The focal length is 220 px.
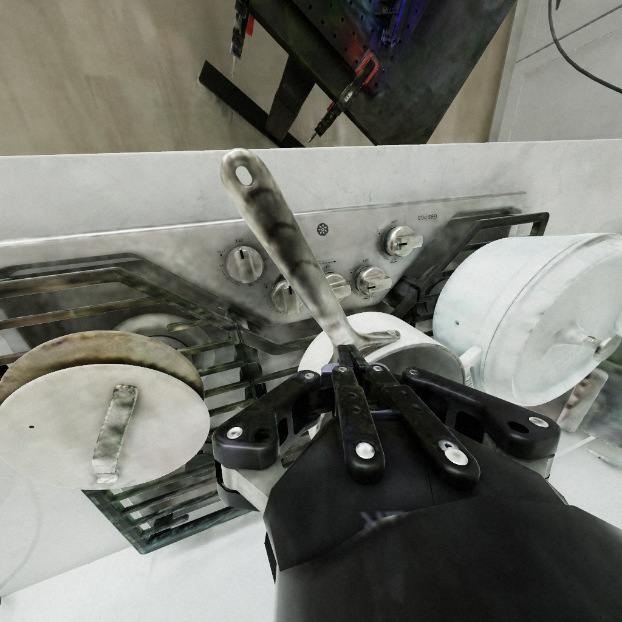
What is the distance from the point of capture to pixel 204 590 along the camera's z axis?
372 mm

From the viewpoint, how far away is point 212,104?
91.7 centimetres

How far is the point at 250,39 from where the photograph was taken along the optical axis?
87.9 centimetres

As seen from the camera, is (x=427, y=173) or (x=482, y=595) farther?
(x=427, y=173)

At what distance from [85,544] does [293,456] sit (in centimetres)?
38.7

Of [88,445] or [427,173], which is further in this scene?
[427,173]

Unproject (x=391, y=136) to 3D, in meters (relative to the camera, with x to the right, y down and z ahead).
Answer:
(0.171, -0.371, 0.473)

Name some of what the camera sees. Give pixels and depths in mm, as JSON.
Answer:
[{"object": "stove grate", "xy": [181, 304], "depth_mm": 243}, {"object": "pale blue pot", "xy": [463, 324], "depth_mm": 297}, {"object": "pan lid", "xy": [58, 426], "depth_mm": 236}]

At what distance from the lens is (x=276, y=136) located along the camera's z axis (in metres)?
0.932

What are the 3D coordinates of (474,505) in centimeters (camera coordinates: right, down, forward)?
(2.5, 3.0, 3.4)

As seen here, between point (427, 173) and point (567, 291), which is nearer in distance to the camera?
point (567, 291)

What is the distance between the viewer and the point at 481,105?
1.251m

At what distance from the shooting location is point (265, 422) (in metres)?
0.084

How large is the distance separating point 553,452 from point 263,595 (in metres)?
0.527

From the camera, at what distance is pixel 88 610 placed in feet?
1.194

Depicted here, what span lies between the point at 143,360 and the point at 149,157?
0.698 ft

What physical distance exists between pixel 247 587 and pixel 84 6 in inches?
64.58

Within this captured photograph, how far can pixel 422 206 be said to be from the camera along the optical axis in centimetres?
33.2
